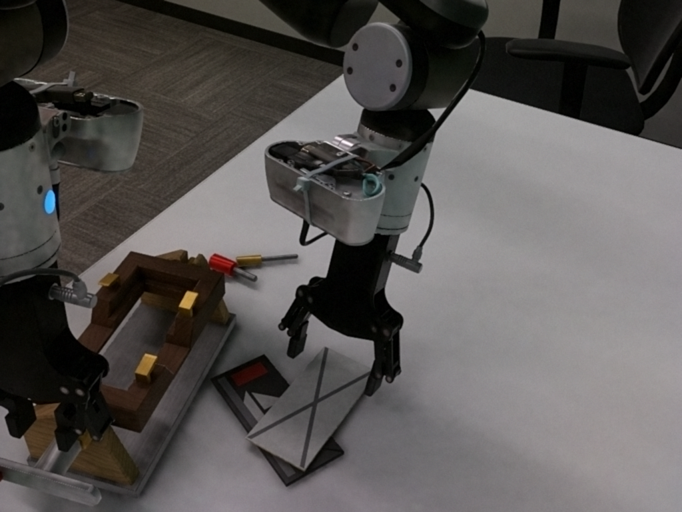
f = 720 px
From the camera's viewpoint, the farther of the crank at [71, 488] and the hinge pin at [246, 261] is the hinge pin.
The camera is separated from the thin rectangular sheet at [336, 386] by 63.1 cm.
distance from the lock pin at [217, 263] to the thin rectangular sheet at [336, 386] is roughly 19.2 cm
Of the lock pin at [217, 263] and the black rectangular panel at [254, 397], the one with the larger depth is the lock pin.
